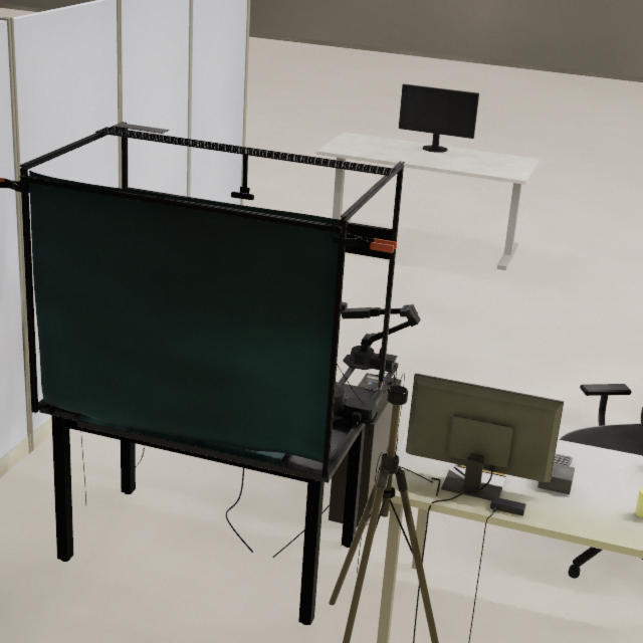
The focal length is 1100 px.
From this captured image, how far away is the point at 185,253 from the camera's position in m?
3.851

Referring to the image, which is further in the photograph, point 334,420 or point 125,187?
point 125,187

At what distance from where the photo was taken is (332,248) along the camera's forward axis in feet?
12.132

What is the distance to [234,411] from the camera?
4065 mm

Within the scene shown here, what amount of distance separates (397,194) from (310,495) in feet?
3.994

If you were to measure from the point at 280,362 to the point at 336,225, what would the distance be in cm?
57.9

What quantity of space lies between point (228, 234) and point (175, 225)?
7.64 inches

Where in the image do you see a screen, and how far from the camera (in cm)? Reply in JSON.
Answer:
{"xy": [476, 428], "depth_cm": 397.8}

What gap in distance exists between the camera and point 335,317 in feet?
12.328

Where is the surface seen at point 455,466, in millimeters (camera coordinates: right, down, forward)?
(505, 547, 4159)

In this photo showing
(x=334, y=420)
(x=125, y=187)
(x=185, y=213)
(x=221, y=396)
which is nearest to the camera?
(x=185, y=213)

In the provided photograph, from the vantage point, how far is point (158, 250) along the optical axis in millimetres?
3874

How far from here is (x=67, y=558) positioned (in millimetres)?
4642

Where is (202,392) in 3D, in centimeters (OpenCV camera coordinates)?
(-43.9, 26.1, 406.7)

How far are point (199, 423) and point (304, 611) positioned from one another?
2.898ft

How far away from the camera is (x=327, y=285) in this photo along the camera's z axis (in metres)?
3.752

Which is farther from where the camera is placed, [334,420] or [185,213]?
[334,420]

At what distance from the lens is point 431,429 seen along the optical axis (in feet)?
13.280
